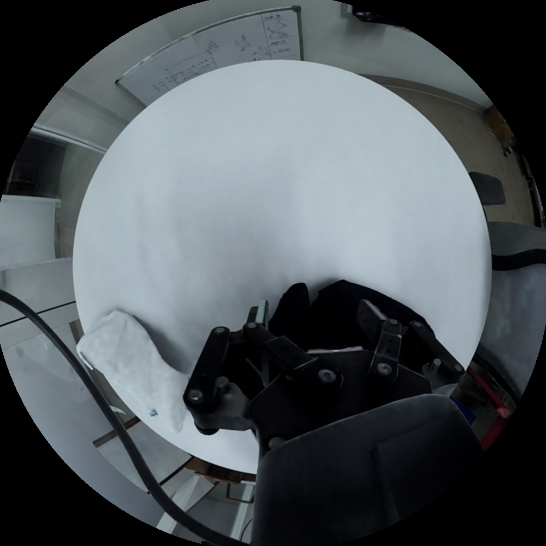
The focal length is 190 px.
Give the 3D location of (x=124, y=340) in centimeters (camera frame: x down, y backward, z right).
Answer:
(11.1, -23.8, -24.5)

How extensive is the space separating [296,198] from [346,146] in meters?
0.099

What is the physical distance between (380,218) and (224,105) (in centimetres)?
27.0

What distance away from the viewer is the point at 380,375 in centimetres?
6.1

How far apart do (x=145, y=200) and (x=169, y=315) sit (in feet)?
0.586

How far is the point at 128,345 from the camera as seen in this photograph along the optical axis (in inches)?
9.10

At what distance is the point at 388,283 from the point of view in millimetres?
212

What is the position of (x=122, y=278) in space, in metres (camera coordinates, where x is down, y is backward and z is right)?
(0.010, -0.259, -0.257)

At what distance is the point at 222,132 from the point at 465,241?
15.31 inches

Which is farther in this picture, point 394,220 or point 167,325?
point 167,325

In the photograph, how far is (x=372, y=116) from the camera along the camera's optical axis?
7.09 inches

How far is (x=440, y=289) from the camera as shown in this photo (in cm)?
20.2

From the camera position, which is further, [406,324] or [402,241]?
[402,241]

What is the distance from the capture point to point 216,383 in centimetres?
6.8

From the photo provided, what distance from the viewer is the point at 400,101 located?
6.52 inches

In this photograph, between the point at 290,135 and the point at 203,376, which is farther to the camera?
the point at 290,135

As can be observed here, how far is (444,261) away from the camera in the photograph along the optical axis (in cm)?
19.6
